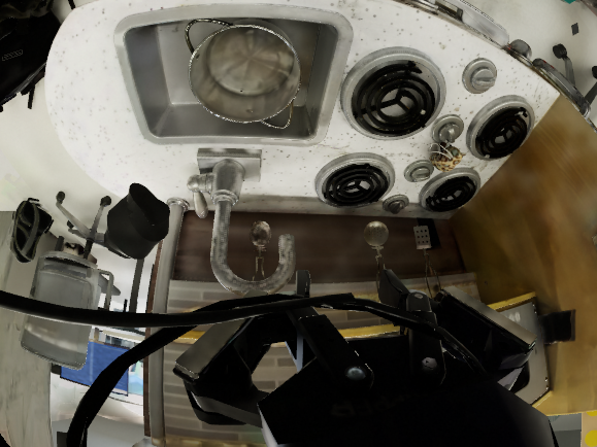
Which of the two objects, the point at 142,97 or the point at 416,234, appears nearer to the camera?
the point at 142,97

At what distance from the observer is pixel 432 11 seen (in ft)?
0.61

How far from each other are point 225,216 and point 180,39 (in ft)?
0.79

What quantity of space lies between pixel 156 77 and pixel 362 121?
0.28 metres

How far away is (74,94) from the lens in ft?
0.70

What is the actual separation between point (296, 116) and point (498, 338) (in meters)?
0.35

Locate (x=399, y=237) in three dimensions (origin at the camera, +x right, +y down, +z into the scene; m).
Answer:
(0.205, 0.029, 0.492)

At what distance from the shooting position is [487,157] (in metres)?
0.33

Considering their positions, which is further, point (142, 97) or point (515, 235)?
point (515, 235)

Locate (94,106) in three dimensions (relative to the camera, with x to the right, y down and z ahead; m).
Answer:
(-0.270, -0.152, 0.237)

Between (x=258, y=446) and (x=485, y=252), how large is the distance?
1.707ft

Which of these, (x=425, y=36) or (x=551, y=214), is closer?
(x=425, y=36)

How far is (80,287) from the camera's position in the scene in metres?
1.02

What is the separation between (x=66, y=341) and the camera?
2.764 ft

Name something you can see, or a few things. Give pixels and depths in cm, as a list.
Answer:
- silver pot (224, 82): 30.6 cm
- hanging utensil (377, 225): 42.3 cm
- faucet (286, 272): 28.6 cm
- desk chair (75, 291): 99.4 cm

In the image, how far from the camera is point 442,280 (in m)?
0.43

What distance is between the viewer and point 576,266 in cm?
20.7

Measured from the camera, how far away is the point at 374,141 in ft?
1.10
